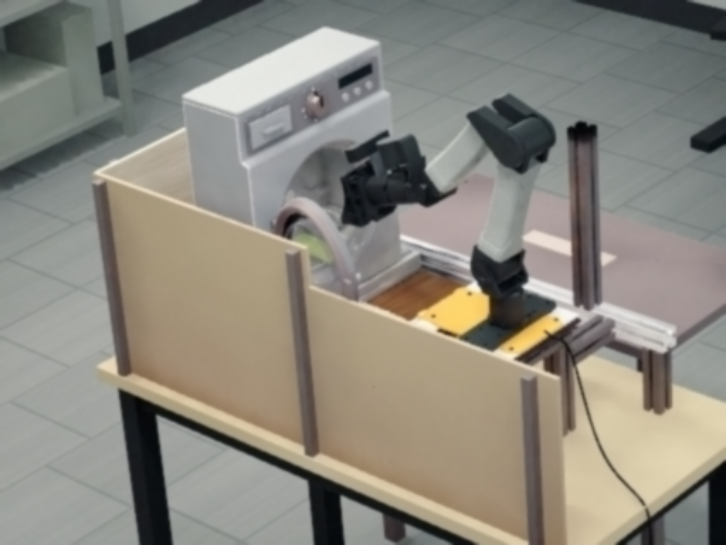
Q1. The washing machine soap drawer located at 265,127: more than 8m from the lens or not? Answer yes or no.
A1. No

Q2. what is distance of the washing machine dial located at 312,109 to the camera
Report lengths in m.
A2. 4.32m

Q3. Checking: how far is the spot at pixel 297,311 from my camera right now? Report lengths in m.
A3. 4.21m

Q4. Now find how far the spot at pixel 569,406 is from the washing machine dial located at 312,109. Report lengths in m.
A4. 0.70m

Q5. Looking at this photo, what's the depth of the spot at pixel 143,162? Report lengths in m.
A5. 4.57m

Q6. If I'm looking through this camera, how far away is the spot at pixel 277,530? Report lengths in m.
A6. 5.47m

